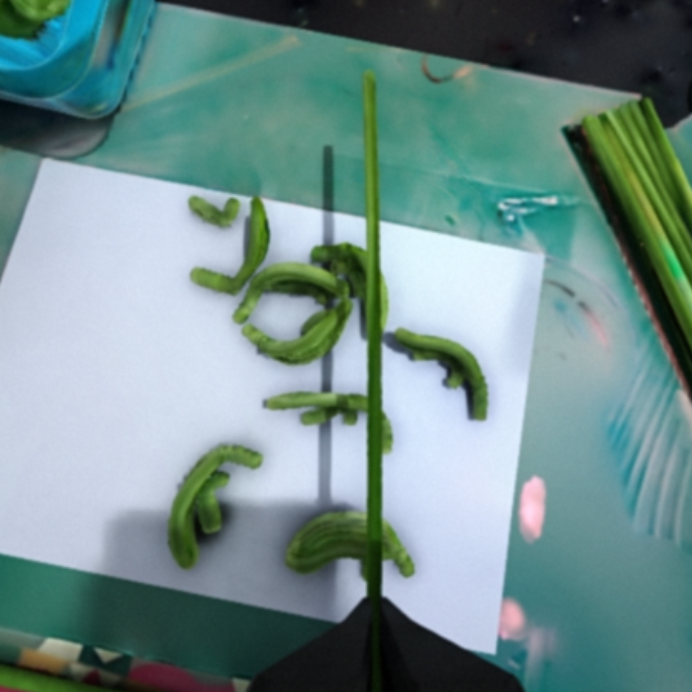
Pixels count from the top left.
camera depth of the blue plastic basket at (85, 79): 7 inches
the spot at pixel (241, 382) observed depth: 8 inches
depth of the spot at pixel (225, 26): 8 inches
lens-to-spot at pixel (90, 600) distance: 7 inches
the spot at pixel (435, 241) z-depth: 8 inches
